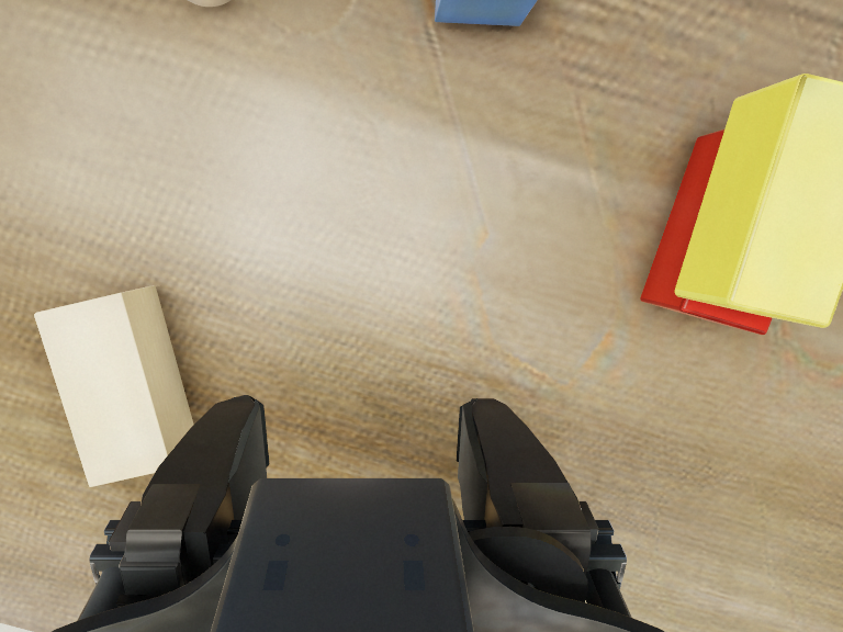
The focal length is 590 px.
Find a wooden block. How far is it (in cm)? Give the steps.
Pixel: (96, 360)
Opposite edges: (94, 298), (143, 474)
Size in pixels = √((143 - 94)² + (474 - 298)²) = 183 px
Real size ≈ 6.0 cm
Distance from the camera = focal length × real size / size in pixels = 590 × 6.0 / 183 = 19.3 cm
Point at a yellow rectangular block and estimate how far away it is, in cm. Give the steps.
Pixel: (809, 192)
Opposite edges: (755, 313), (828, 79)
Size in pixels = √((828 - 755)² + (313 - 79)²) = 245 px
Real size ≈ 6.1 cm
Distance from the camera = focal length × real size / size in pixels = 590 × 6.1 / 245 = 14.7 cm
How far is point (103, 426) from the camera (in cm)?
19.3
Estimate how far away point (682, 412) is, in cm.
22.2
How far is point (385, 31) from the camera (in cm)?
20.4
